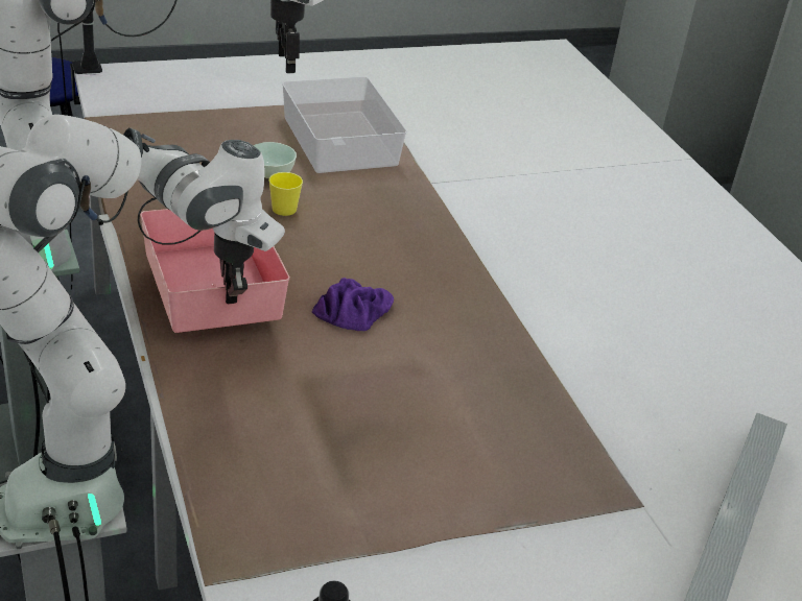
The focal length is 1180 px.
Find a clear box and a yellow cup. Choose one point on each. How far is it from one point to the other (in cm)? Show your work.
Clear box: at (332, 139), depth ≈ 286.9 cm
Yellow cup: at (291, 183), depth ≈ 277.0 cm
Difference across the image ≈ 14.7 cm
Depth difference = 286.9 − 277.0 = 9.9 cm
Total distance = √(difference across the image² + depth difference²) = √(14.7² + 9.9²) = 17.7 cm
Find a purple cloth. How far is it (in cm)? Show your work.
Position in the image: (354, 310)
Edges: (321, 295), (383, 314)
Size in pixels = √((383 − 321)² + (314 − 295)²) = 65 px
Actual size ≈ 13.9 cm
Depth = focal length × actual size / size in pixels = 1180 × 13.9 / 65 = 252.3 cm
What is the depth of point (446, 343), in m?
2.422
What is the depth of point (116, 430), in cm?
319.6
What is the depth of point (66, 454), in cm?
198.6
